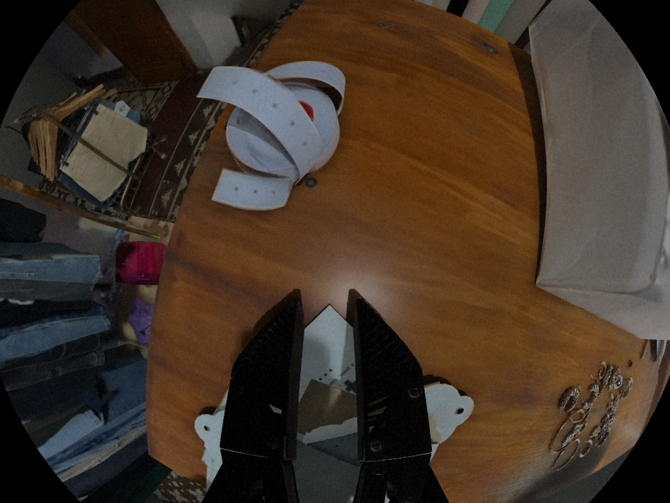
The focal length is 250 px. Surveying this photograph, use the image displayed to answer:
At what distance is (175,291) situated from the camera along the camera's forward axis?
13.8 cm

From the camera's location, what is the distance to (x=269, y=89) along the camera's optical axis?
0.294 ft

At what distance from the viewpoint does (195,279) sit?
0.456 ft

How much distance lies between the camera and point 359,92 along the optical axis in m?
0.150

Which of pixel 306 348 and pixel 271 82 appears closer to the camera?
pixel 271 82

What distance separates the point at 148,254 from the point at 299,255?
1042 millimetres

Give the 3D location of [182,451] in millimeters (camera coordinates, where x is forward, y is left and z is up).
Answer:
(127, 125, -164)

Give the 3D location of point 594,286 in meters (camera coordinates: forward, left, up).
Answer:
(0.086, -0.153, -0.021)

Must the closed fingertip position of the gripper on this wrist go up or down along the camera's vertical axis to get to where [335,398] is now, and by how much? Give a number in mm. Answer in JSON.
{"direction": "down", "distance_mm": 49}

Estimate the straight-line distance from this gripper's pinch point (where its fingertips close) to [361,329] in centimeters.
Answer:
2.6

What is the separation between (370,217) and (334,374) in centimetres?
9.4

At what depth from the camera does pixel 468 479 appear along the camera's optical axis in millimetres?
124

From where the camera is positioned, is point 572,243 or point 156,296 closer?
point 572,243

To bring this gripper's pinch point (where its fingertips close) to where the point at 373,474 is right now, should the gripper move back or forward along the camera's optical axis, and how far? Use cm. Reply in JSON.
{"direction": "back", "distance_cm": 6.7}

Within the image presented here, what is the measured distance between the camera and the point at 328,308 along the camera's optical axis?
0.133 metres

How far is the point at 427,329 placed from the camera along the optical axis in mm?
137

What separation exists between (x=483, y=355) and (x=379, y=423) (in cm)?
10.5

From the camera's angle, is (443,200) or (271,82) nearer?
(271,82)

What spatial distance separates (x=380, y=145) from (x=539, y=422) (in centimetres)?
27.2

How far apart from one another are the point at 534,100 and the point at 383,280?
0.237 meters

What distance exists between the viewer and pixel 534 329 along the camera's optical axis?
0.136m

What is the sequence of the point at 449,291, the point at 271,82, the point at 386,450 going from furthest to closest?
1. the point at 449,291
2. the point at 271,82
3. the point at 386,450

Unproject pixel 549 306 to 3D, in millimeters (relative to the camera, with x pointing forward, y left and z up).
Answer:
(137, -167, -43)

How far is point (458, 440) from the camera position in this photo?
0.129 m

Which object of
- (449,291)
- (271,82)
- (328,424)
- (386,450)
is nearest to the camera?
(386,450)

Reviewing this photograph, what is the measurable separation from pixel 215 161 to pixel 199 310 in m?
0.099

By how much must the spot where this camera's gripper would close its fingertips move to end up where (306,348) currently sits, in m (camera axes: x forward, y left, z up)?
(0.007, 0.012, -0.022)
